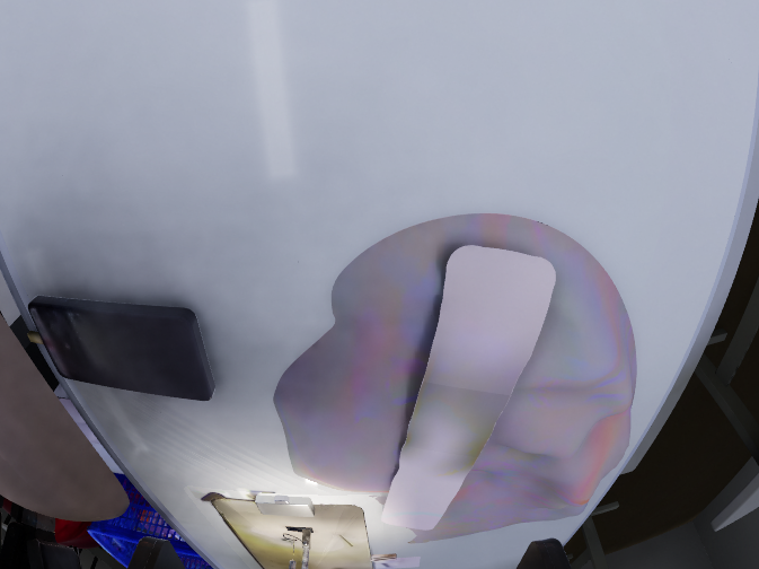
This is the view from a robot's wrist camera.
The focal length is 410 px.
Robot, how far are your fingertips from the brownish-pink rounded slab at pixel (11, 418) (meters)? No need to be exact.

Around 0.15m to the brownish-pink rounded slab at pixel (11, 418).

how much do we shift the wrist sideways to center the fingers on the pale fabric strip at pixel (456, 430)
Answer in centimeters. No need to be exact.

Probably 7cm to the right.

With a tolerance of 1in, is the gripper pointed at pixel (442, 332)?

Nope.

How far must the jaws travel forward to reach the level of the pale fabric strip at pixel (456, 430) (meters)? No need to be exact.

0.14m forward.

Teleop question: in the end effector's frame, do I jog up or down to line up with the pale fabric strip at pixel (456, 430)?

In the tool frame, the vertical direction toward the pale fabric strip at pixel (456, 430) is down.

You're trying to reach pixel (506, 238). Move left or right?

Hmm, right.

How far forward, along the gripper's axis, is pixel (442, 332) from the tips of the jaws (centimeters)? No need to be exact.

Roughly 12cm.

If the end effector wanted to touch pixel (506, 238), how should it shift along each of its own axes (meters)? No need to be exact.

Measured from the fingertips in the gripper frame, pixel (506, 238) lies 0.08m to the right, 0.04m up and 0.14m forward.

